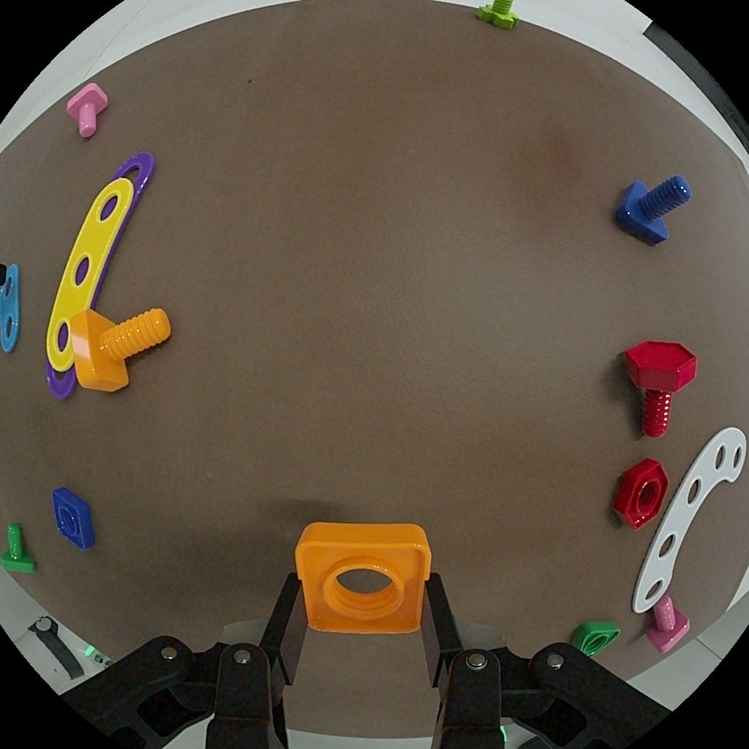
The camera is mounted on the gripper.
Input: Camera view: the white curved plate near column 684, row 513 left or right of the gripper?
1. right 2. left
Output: 1
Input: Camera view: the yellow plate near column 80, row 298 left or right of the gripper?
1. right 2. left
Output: 2
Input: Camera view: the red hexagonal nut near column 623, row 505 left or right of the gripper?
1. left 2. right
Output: 2
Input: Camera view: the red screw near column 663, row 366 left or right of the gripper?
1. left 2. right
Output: 2
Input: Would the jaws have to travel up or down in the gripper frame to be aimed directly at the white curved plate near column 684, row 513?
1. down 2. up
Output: 1
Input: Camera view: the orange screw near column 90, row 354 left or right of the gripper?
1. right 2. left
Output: 2
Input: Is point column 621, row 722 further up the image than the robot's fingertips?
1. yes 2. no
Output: 2
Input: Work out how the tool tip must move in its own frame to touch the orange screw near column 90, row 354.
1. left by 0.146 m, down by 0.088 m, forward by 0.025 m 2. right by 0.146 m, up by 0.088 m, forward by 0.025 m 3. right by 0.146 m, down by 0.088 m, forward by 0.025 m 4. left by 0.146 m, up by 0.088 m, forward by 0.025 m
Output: 4
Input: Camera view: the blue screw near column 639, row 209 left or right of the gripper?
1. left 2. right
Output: 2
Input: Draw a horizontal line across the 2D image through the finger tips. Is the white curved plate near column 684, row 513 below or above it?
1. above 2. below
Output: 1
